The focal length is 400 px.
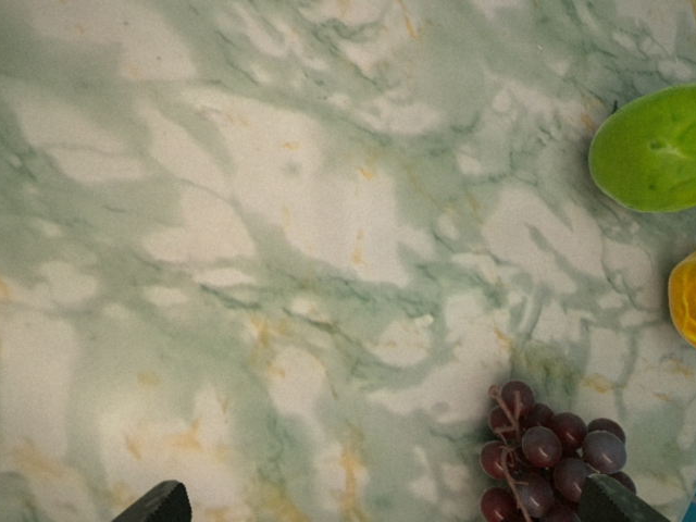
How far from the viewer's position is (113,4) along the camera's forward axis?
173mm

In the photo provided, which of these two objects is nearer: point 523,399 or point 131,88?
point 131,88

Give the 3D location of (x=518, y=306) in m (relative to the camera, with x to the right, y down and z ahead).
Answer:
(0.098, 0.026, 0.223)

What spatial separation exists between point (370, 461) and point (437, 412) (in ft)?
0.143

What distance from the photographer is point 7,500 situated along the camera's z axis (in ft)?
0.552

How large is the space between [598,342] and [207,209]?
9.37 inches

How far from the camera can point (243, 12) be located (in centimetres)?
18.5

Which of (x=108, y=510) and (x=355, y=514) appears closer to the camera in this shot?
(x=108, y=510)

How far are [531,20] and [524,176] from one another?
0.090 metres

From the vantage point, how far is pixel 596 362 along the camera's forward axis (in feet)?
0.778

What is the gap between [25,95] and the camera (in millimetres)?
167

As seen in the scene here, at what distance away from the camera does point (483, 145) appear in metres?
0.216

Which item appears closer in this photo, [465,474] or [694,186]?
[694,186]

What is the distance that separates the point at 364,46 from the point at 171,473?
0.222 meters

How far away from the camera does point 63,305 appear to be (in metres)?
0.171

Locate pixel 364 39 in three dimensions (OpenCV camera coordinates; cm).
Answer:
(0.9, -11.1, 19.9)

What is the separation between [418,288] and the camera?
0.208 meters
